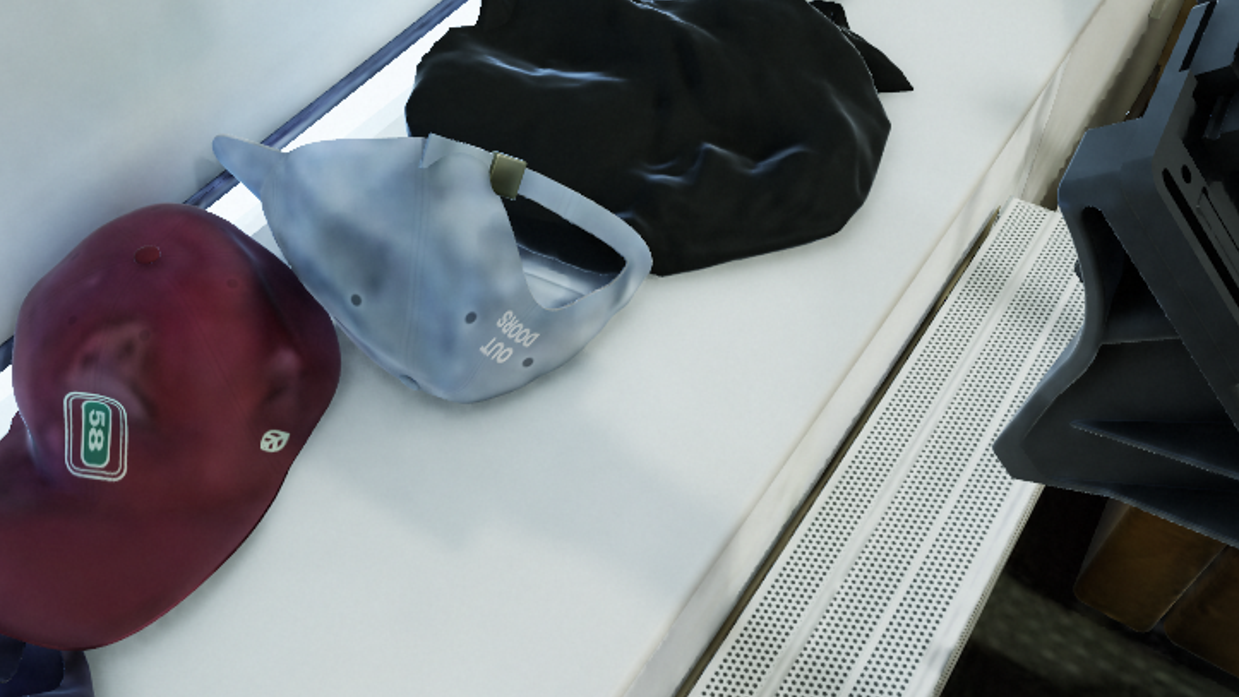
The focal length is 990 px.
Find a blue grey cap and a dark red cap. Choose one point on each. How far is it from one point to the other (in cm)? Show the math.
Blue grey cap: pixel (400, 216), depth ≈ 52.3 cm
Dark red cap: pixel (158, 363), depth ≈ 51.0 cm
Offset in the image plane ≈ 14.5 cm
Depth offset = 52.3 - 51.0 = 1.3 cm
Straight-line distance = √(offset in the image plane² + depth offset²) = √(14.5² + 1.3²) = 14.6 cm
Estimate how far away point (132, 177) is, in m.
0.624
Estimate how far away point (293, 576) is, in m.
0.514
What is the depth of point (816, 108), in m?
0.670
